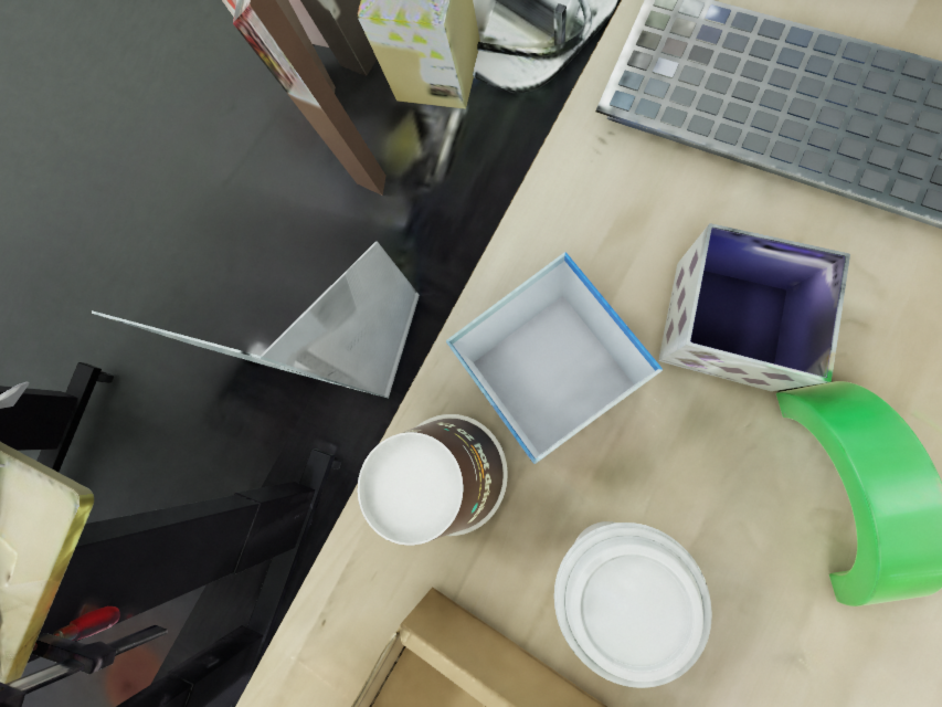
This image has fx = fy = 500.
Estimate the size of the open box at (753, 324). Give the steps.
True span ~ 10.1 cm
Edges: (741, 383), (772, 236)
Span in pixels = sqrt((772 - 741)**2 + (383 - 236)**2) = 150 px
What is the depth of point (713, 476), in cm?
35.8
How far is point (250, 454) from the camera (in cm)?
134.0
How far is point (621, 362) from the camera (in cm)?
36.4
